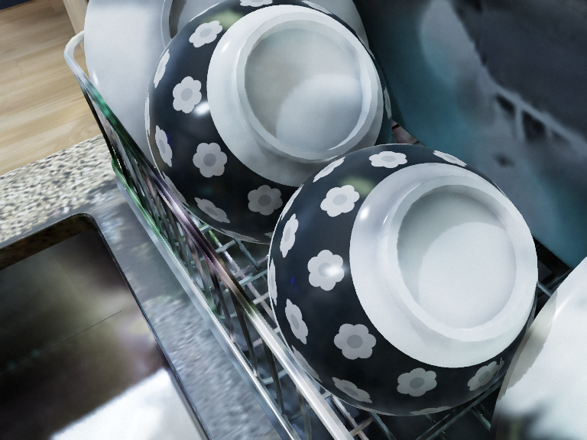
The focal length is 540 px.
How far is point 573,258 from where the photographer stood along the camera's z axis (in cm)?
32.7

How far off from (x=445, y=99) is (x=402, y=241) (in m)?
0.18

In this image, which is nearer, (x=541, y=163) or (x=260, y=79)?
(x=260, y=79)

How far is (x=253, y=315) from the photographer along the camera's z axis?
7.96 inches

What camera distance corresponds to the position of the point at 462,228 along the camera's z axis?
9.02 inches

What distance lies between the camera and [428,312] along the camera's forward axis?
21.7 centimetres

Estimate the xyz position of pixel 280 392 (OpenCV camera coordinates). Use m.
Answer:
(-0.006, 0.079, 0.249)

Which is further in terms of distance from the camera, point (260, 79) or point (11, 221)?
point (11, 221)

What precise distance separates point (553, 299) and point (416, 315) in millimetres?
70

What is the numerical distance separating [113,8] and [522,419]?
12.28 inches

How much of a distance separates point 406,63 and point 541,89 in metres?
0.11

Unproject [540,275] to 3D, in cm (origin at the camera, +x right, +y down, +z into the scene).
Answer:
(16.2, 3.6, 35.8)

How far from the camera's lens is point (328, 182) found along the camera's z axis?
0.25 metres

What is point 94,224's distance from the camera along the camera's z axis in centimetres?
42.0

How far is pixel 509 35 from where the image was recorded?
294 millimetres

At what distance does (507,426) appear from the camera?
20.9cm

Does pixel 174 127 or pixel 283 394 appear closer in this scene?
pixel 174 127
